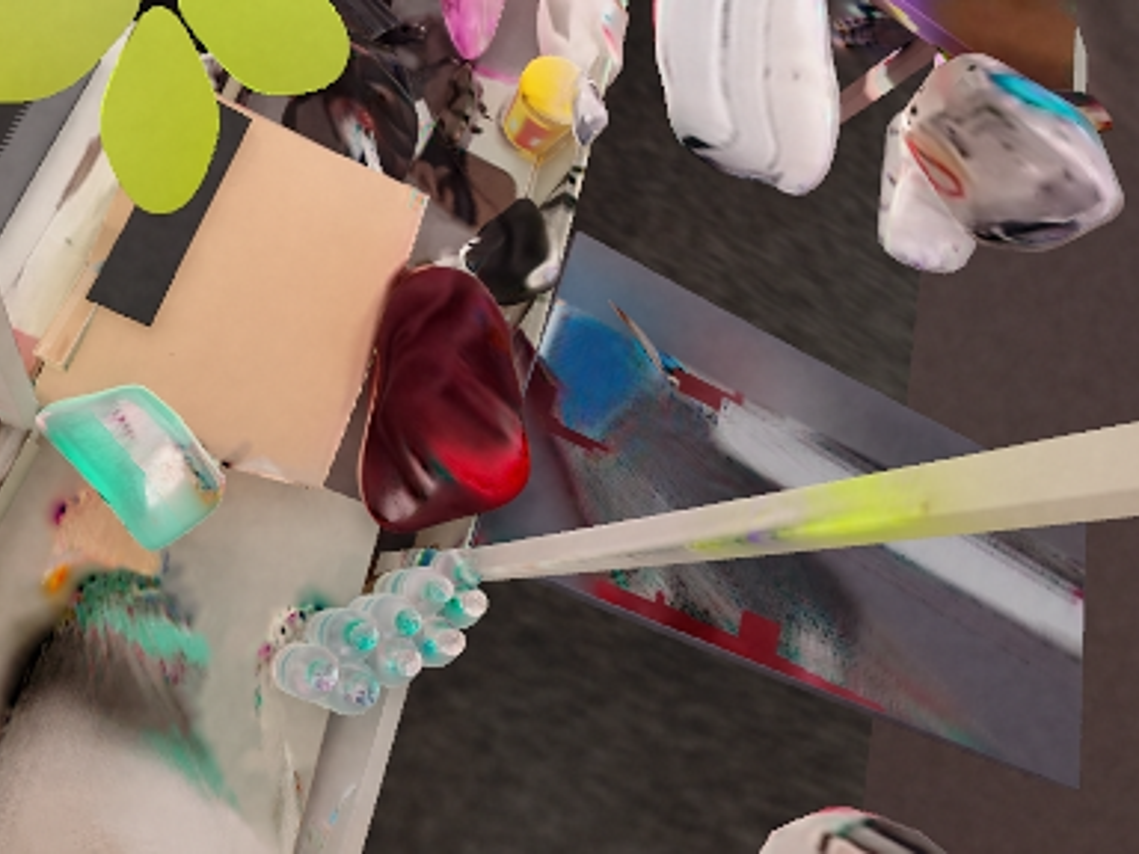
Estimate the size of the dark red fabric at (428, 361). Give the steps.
Physical size: about 37.2 cm
Edges: (415, 267), (451, 521)
Size in the image = sqrt((451 - 415)^2 + (521 - 267)^2) = 257 px
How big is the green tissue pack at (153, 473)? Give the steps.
Physical size: about 18.9 cm
Edges: (84, 394), (197, 524)
Size in the image = sqrt((197 - 84)^2 + (524 - 394)^2) = 172 px
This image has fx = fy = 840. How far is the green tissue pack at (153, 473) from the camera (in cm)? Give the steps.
Depth = focal length * physical size / size in the image = 840 * 18.9 / 172 = 92.3 cm
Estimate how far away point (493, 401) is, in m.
1.126
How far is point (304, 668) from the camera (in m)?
0.945
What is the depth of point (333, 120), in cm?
120.5
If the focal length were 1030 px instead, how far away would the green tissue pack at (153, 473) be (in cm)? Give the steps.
Depth = focal length * physical size / size in the image = 1030 * 18.9 / 172 = 113.2 cm
